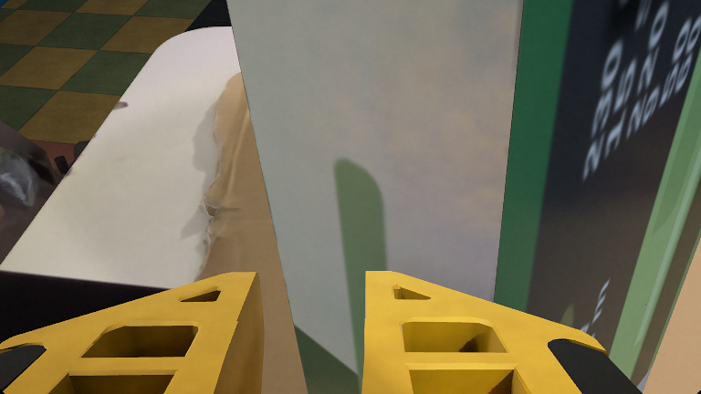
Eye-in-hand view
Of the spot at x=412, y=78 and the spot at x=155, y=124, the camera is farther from the spot at x=155, y=124.
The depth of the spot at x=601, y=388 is 6.4 cm.
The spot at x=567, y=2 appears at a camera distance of 8.5 cm.
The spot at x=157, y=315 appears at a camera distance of 8.2 cm.
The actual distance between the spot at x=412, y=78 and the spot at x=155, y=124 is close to 57.0 cm.
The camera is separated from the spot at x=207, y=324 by 8.0 cm.
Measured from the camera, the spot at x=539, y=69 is 8.8 cm away.
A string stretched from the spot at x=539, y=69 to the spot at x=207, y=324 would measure 5.2 cm.
